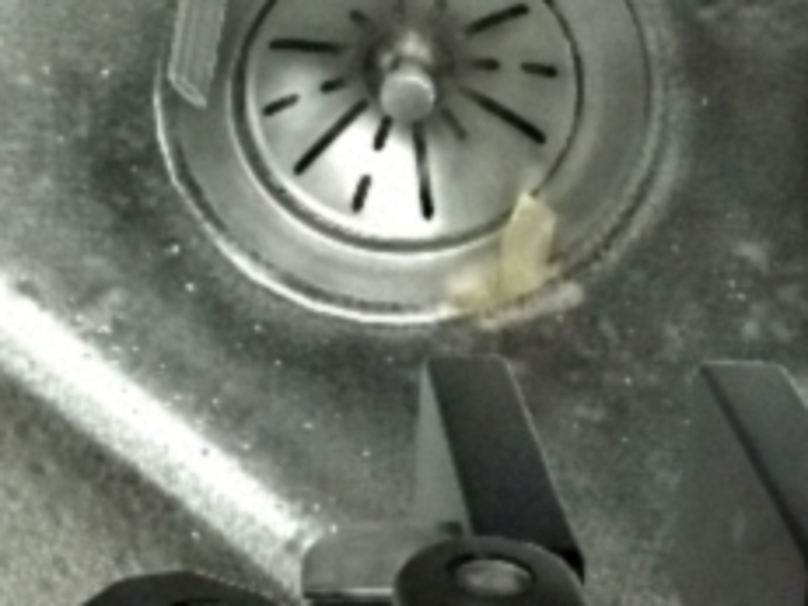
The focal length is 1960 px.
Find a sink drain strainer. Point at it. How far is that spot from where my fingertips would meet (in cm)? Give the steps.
Where the fingertips would meet: at (587, 467), depth ~ 16.9 cm
Sink drain strainer: at (404, 82), depth ~ 47.3 cm
Forward = object depth - fingertip depth = 47.3 - 16.9 = 30.4 cm
Right of the fingertips ~ 2.2 cm
Down from the fingertips ~ -8.0 cm
Straight-line distance = sqrt(forward**2 + right**2 + down**2) = sqrt(30.4**2 + 2.2**2 + (-8.0)**2) = 31.5 cm
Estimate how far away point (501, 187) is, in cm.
49.3
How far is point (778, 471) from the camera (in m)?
0.144
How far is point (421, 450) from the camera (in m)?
0.165
